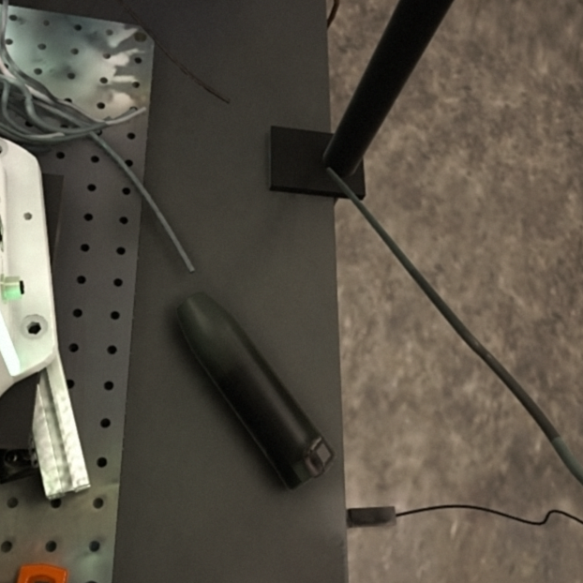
Query: How long does the black cylinder at (x=289, y=444) measure from end to end? Answer in a sentence.
Result: I make the black cylinder at (x=289, y=444) about 15.0 centimetres.
Query: I'm wondering whether the black cylinder at (x=289, y=444) is less wide than 8 centimetres.
Result: Yes.
Query: In this picture, how far from the camera is the black cylinder at (x=289, y=444)? Tell me briefly.
Result: Estimated at 43.1 centimetres.
